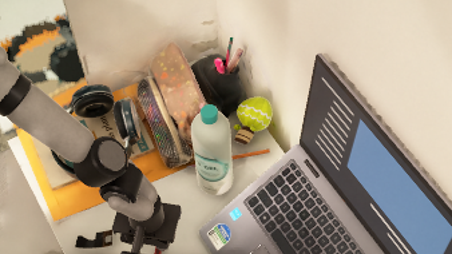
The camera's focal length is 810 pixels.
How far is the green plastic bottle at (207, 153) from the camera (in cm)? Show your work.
Actual span ≈ 6.4 cm
Opposite edges: (193, 154), (231, 152)
Apparent span = √((231 − 193)² + (154 − 152)²) = 38 px
Distance = focal length × actual span ÷ apparent span = 810 × 6.4 ÷ 38 = 136.4 cm
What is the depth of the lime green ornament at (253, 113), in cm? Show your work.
Actual span ≈ 8.6 cm
Opposite edges: (249, 141), (257, 96)
Apparent span = √((257 − 249)² + (141 − 96)²) = 46 px
Distance = focal length × actual span ÷ apparent span = 810 × 8.6 ÷ 46 = 151.4 cm
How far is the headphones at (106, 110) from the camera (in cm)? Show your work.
Actual span ≈ 14.2 cm
Opposite edges: (78, 89), (140, 136)
Apparent span = √((140 − 78)² + (136 − 89)²) = 78 px
Distance = focal length × actual span ÷ apparent span = 810 × 14.2 ÷ 78 = 147.5 cm
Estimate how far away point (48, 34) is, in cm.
142.9
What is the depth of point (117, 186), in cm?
120.4
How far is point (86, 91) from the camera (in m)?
1.498
